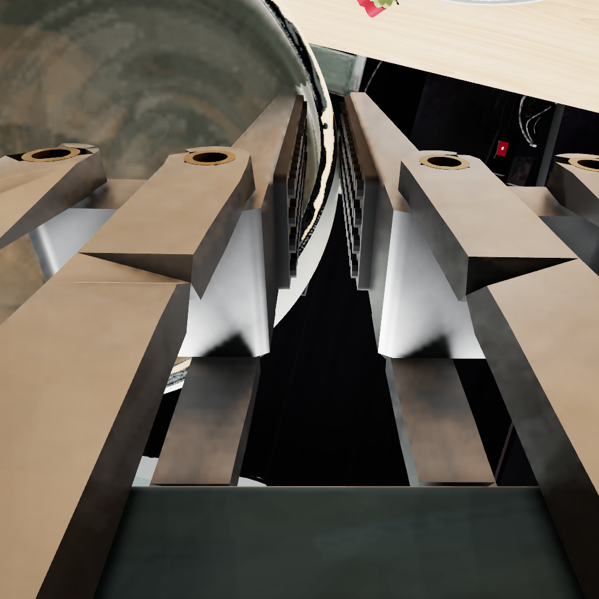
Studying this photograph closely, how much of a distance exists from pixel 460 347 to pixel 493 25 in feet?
1.210

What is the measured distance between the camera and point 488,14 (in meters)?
0.305

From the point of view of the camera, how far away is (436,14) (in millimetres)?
327

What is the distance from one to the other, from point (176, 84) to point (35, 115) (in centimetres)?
5.2

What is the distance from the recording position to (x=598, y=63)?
0.334 meters

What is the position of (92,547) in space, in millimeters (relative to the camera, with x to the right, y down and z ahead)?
(-8, 9, 17)

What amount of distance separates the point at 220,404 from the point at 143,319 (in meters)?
0.033

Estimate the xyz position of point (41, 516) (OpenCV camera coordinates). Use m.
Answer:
(-0.009, 0.007, 0.016)

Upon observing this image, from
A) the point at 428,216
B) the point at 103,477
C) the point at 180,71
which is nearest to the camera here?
the point at 103,477

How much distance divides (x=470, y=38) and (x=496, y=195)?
1.319 feet

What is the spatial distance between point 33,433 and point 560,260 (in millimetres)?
33

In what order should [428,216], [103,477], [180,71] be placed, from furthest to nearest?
[180,71] → [428,216] → [103,477]

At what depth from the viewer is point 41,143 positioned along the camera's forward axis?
0.164 metres

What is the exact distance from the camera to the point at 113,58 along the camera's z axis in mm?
157

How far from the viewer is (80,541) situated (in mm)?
16

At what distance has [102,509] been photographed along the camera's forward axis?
18 millimetres

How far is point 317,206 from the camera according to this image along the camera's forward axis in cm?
10.3

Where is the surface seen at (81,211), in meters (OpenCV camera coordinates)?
(-0.024, -0.010, 0.050)

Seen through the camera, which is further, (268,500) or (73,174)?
(73,174)

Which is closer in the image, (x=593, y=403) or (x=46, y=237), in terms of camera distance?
(x=593, y=403)

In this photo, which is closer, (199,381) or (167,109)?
(199,381)

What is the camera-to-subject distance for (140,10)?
14.7cm

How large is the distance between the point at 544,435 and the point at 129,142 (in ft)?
0.596
